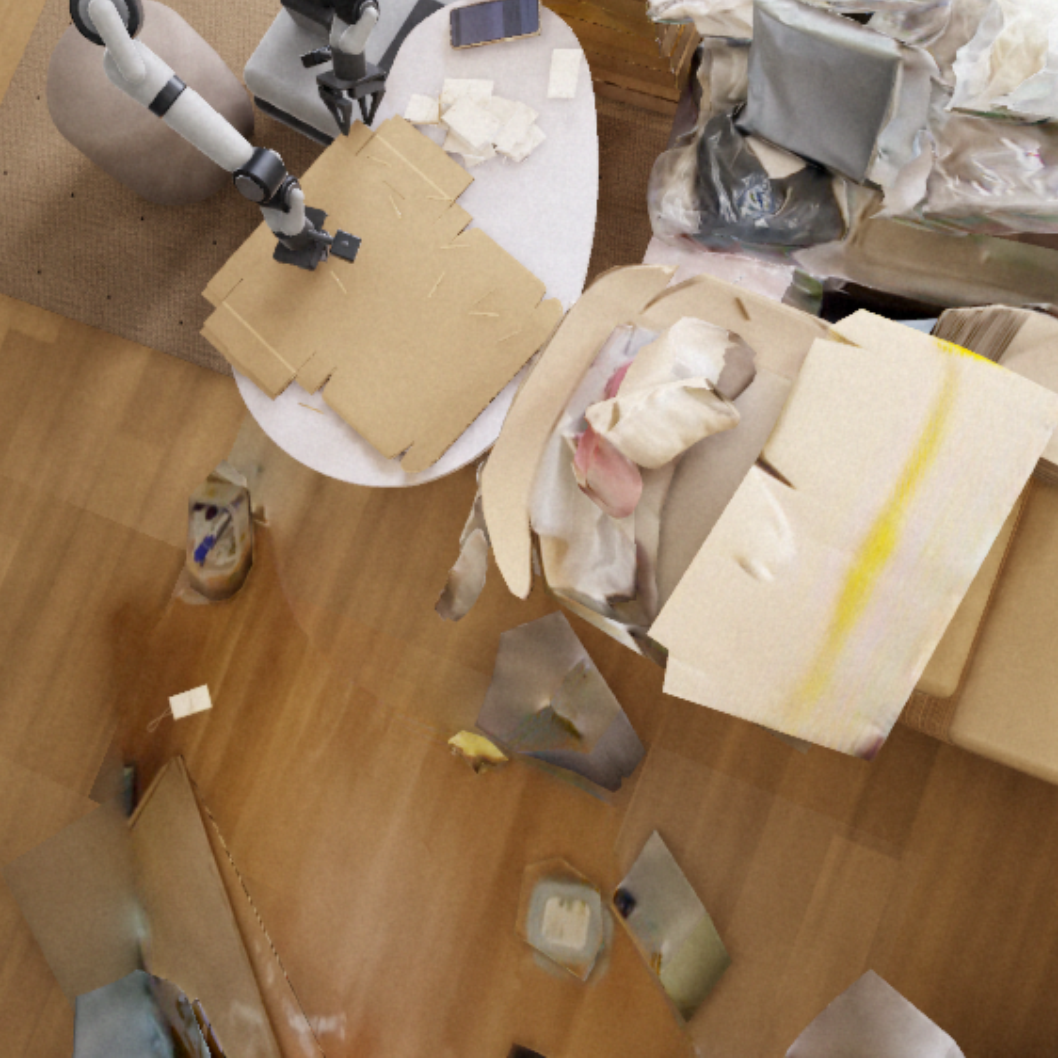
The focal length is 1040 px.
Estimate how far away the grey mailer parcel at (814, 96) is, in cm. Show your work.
True span ≈ 23.4 cm
Edge pixels: (790, 154), (848, 17)
Apparent span = √((848 - 790)² + (154 - 17)²) = 149 px
Depth = focal length × true span / apparent span = 1040 × 23.4 / 149 = 163.3 cm
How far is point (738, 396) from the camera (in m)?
1.37
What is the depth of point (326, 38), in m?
2.15
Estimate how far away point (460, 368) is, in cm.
175.3
